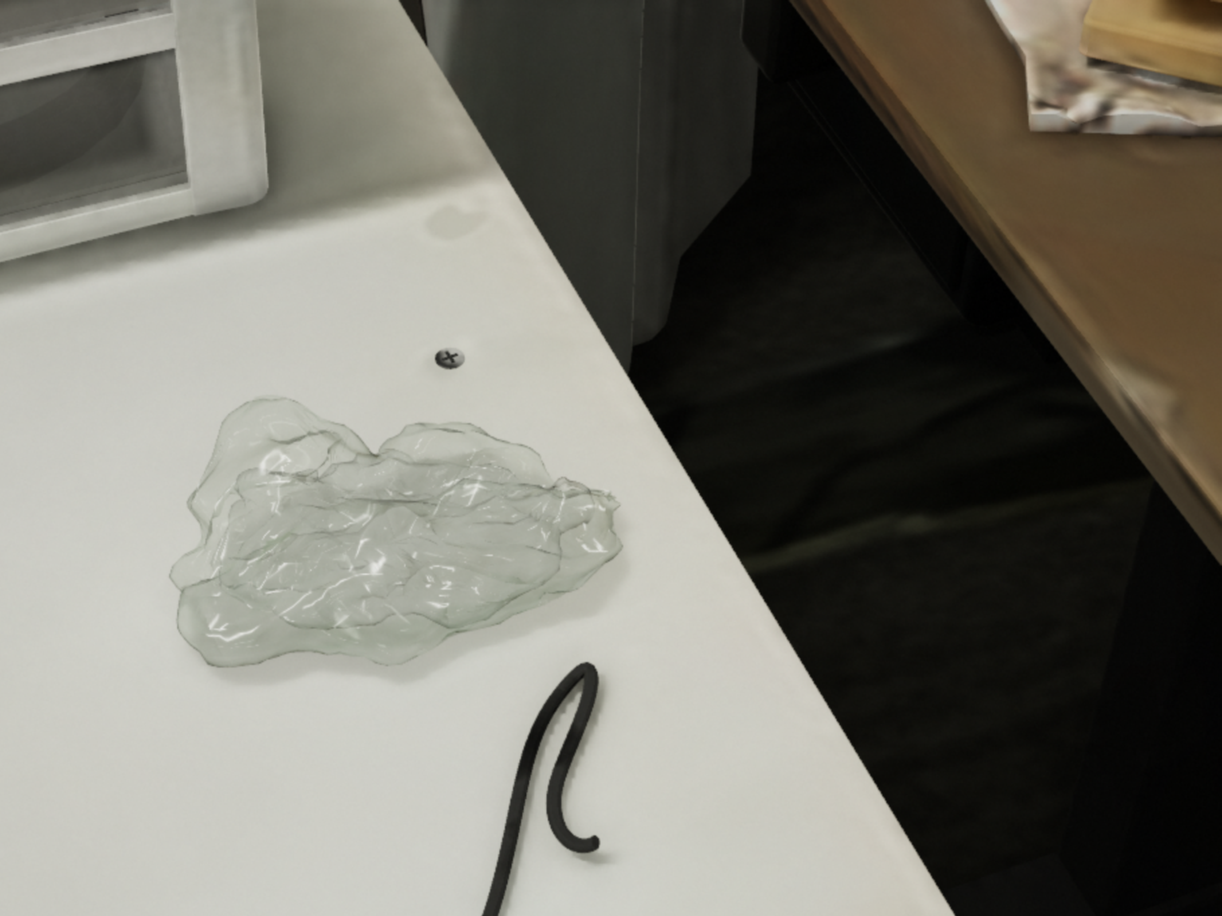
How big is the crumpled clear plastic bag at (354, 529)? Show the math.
Actual size: about 9.1 cm
Endpoints: (200, 531), (614, 528)
Size in pixels = sqrt((614 - 200)^2 + (531 - 528)^2) = 414 px
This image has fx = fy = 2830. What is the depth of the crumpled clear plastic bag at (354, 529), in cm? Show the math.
Distance = focal length * actual size / size in pixels = 2830 * 9.1 / 414 = 62.2 cm
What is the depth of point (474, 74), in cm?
154.8
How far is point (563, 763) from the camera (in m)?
0.592
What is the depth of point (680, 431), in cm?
178.0
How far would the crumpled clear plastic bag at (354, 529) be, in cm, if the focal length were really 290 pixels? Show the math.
Distance = focal length * actual size / size in pixels = 290 * 9.1 / 414 = 6.4 cm
